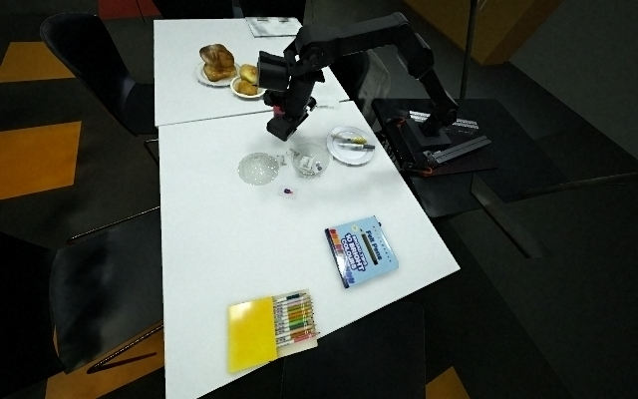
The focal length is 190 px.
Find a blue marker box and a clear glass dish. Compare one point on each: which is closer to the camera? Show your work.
Blue marker box: pixel (358, 255), depth ≈ 50.4 cm
Clear glass dish: pixel (260, 173), depth ≈ 57.5 cm
Compare the depths: 50.4 < 57.5
Closer to the camera: blue marker box
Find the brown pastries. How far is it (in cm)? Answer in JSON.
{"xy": [212, 55], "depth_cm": 71.2}
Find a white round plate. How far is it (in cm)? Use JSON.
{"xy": [346, 157], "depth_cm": 67.8}
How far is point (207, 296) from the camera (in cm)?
43.3
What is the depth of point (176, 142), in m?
0.612
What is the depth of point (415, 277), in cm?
51.7
